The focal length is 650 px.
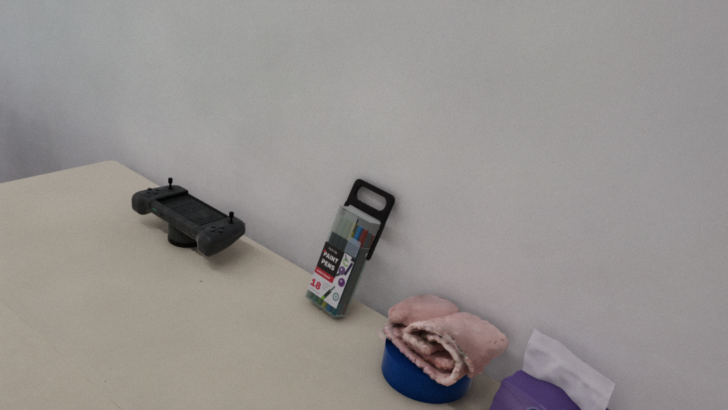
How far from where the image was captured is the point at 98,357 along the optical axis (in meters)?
0.806

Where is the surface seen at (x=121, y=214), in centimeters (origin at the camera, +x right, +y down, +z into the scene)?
(-43.2, 1.8, 115.4)

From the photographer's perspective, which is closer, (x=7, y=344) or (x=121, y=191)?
(x=7, y=344)

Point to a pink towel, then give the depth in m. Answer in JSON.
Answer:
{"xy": [435, 352], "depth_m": 0.804}

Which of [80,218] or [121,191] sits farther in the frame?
[121,191]

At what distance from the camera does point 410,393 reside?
2.660ft

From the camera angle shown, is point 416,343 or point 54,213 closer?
point 416,343

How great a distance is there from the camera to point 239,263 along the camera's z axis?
3.469 ft

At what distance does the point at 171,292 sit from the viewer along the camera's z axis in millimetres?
956

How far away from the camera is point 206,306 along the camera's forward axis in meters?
0.936

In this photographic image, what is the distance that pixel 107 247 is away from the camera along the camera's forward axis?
1.045 meters

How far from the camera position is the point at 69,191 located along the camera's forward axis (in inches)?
47.74

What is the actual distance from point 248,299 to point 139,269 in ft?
0.598

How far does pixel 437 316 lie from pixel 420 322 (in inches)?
2.57

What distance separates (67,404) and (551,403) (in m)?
0.546

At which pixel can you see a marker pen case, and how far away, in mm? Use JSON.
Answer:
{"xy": [335, 279], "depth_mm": 940}

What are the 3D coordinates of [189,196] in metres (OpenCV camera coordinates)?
(-0.307, -0.015, 1.138)

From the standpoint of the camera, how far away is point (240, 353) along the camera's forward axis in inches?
33.43

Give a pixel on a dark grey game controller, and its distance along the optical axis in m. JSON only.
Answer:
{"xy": [165, 199], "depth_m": 1.112}

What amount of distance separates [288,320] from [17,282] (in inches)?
15.36
